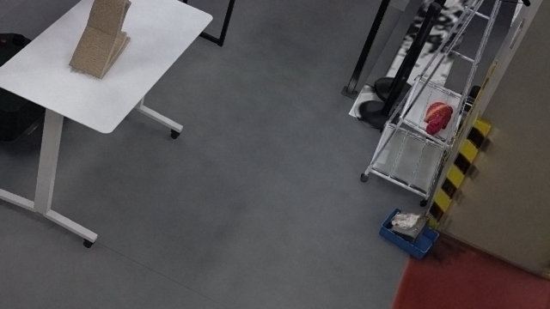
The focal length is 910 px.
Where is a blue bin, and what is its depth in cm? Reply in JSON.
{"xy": [386, 227], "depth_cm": 505.5}
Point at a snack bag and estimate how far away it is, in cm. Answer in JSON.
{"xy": [432, 124], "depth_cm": 506.5}
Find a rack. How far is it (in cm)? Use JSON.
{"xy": [411, 114], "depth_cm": 520.3}
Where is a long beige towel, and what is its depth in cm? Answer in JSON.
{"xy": [106, 20], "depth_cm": 409.4}
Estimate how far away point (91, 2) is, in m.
4.58
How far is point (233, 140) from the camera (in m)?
5.34
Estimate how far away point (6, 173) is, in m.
4.63
